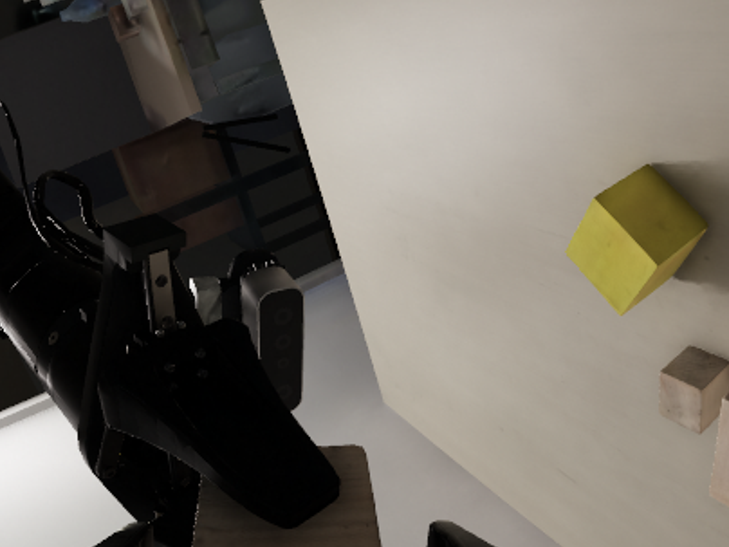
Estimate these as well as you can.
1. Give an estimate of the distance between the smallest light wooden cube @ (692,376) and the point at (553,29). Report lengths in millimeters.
The direct distance between the smallest light wooden cube @ (692,376) and the point at (553,29) works out to 259mm.
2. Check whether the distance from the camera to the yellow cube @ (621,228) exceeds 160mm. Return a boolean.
true
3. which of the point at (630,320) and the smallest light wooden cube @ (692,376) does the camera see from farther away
Comparing how far the point at (630,320) and the smallest light wooden cube @ (692,376) are from the camera, the farther is the point at (630,320).
